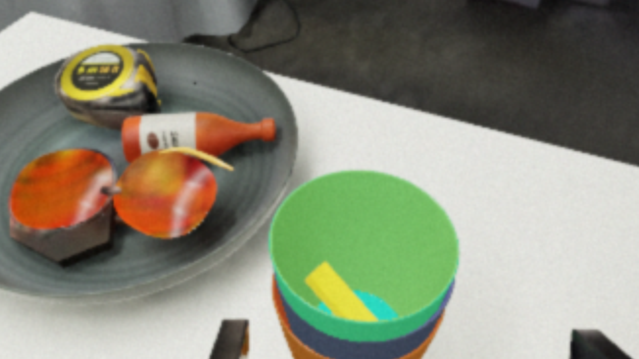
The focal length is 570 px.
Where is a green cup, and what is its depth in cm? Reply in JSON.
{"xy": [371, 212], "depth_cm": 27.5}
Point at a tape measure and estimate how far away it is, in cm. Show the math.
Pixel: (106, 93)
Opposite edges: (61, 100), (155, 76)
Size in pixels = √((155 − 61)² + (100 − 76)²) = 97 px
Physical size ≈ 7.3 cm
Depth = focal length × physical size / size in pixels = 570 × 7.3 / 97 = 42.9 cm
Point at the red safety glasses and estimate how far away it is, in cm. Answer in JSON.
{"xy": [177, 197], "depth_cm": 35.6}
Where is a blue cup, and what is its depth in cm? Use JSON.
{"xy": [402, 348], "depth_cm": 22.9}
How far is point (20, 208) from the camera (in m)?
0.372
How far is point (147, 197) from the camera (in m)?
0.360
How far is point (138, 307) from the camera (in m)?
0.344
